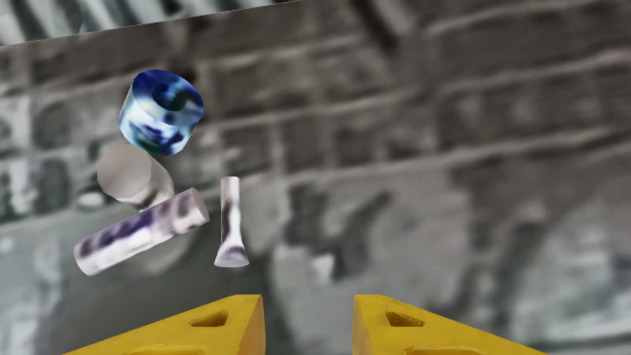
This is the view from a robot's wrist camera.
Prompt: Along the approach direction, how far must the gripper still advance to reach the short gray cylinder @ (146, 190)?
Response: 3.7 centimeters

Prompt: so is the short gray cylinder @ (146, 190) left of the tool tip or what
Write 1 for yes and 0 for no.
Response: 1

Prompt: For the fingertips, which is closer: the point at (562, 65) or the short blue hollow cylinder @ (147, 106)?
Response: the short blue hollow cylinder @ (147, 106)

Prompt: Left or right of the gripper: the bolt?
Response: left

